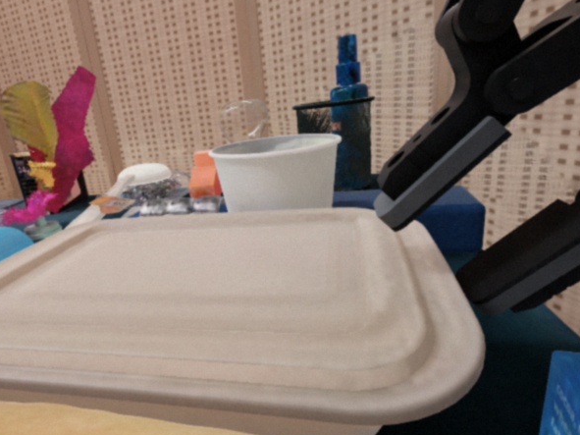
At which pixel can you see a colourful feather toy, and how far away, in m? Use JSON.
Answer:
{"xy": [27, 115], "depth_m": 0.307}

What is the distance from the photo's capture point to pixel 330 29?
84.5 cm

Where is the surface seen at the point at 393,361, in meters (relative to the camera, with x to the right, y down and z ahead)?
(0.020, 0.029, 0.080)

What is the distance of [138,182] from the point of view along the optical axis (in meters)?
0.43

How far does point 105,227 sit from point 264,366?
0.480 ft

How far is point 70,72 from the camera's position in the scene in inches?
43.98

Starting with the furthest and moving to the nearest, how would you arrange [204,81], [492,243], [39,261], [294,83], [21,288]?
[204,81] → [294,83] → [492,243] → [39,261] → [21,288]

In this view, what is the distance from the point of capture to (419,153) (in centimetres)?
11.2

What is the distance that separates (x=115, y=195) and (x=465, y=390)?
386 mm

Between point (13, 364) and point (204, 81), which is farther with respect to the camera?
point (204, 81)

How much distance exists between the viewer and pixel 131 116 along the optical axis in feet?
3.66

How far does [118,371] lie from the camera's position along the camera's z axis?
0.08 m

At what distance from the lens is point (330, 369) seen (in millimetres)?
78

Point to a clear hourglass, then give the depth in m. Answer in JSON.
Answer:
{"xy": [255, 115], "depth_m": 0.392}

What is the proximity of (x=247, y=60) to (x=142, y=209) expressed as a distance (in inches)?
30.53

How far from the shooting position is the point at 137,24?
1029 mm

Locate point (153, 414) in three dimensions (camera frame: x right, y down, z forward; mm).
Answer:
(-38, 54, 99)

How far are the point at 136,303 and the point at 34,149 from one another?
32.3 cm

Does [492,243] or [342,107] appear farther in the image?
[492,243]
